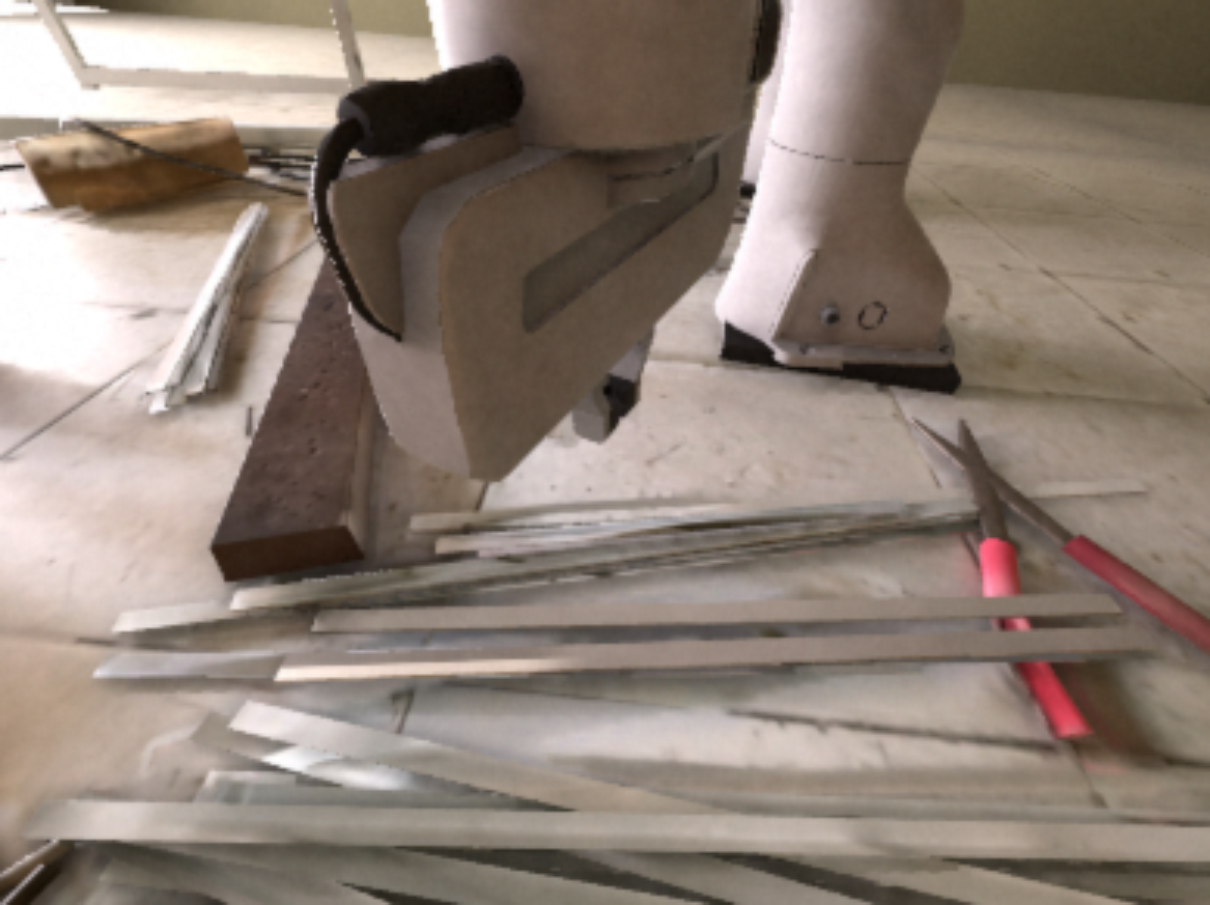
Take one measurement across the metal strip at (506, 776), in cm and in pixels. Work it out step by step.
True span ≈ 18.2 cm
Edge pixels: (236, 715), (671, 814)
Apparent span = √((671 - 236)² + (814 - 715)²) = 446 px
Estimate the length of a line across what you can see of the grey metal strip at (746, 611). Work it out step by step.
True span ≈ 41.5 cm
Edge pixels: (314, 622), (1116, 603)
Apparent span = √((1116 - 314)² + (622 - 603)²) = 802 px
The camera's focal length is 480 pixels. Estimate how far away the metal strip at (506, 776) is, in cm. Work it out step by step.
Distance from the camera = focal length × true span / apparent span = 480 × 18.2 / 446 = 19.6 cm
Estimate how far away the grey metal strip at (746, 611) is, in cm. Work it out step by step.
Distance from the camera = focal length × true span / apparent span = 480 × 41.5 / 802 = 24.8 cm
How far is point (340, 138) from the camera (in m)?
0.087
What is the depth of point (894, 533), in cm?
30.0
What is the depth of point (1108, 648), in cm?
23.3
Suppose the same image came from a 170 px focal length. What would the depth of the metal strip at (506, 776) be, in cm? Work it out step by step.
Distance from the camera = focal length × true span / apparent span = 170 × 18.2 / 446 = 6.9 cm
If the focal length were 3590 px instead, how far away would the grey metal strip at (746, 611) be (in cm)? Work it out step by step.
Distance from the camera = focal length × true span / apparent span = 3590 × 41.5 / 802 = 185.8 cm
